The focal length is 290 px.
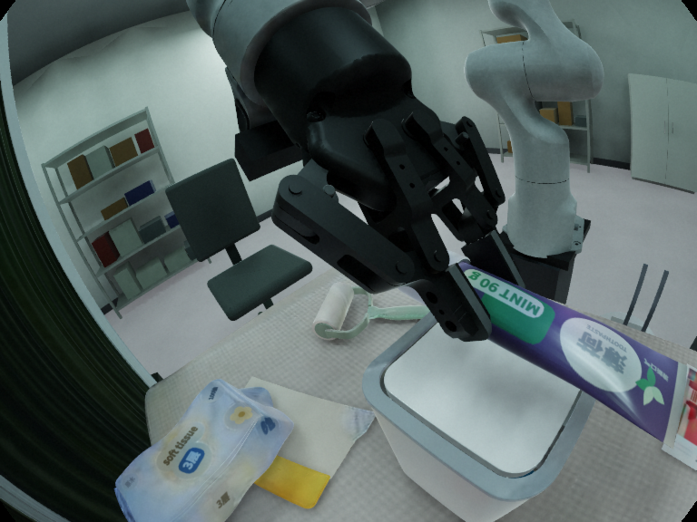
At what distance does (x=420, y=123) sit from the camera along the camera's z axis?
123mm

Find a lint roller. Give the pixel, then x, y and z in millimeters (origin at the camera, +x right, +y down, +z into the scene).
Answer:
(324, 327), at (-37, 103, 441)

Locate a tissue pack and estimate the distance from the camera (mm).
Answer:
(172, 473), 210 mm

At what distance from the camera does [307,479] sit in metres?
0.26

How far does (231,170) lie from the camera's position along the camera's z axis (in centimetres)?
136.8

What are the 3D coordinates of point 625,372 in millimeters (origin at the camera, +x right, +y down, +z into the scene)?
(113, 46, 74)

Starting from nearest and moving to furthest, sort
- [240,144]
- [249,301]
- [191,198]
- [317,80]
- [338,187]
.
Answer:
[317,80] → [338,187] → [240,144] → [249,301] → [191,198]

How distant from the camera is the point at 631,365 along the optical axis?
0.07m

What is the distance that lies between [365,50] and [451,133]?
0.08m

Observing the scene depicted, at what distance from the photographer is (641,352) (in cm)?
7.7

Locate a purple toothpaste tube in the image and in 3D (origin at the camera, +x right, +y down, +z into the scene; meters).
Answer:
(547, 333), at (0.083, 0.030, 0.099)

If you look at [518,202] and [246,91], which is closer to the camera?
[246,91]

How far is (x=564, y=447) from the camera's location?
3.83 inches

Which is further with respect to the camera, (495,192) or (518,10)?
(518,10)

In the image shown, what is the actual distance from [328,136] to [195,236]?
1.44 m

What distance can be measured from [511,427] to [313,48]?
0.684 feet

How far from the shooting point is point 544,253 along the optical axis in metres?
0.46

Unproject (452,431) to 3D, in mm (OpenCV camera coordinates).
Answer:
(56, 92, 132)

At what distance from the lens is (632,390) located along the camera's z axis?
6.8 centimetres

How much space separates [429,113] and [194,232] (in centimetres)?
144.2
